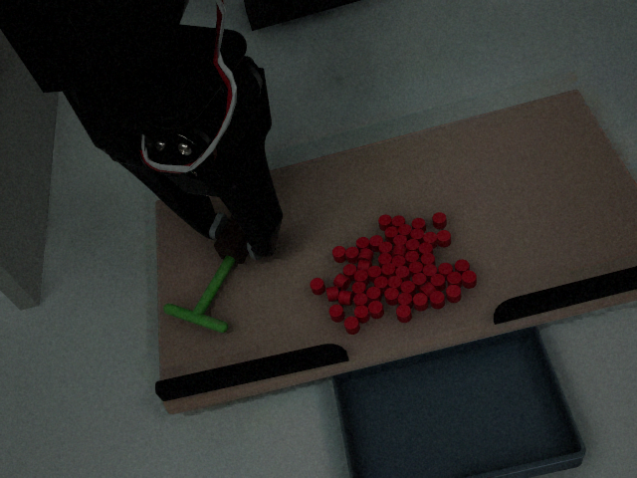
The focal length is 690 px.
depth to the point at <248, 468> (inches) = 10.8
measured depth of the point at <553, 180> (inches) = 12.0
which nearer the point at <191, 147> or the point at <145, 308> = point at <191, 147>
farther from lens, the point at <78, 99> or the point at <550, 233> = point at <550, 233>
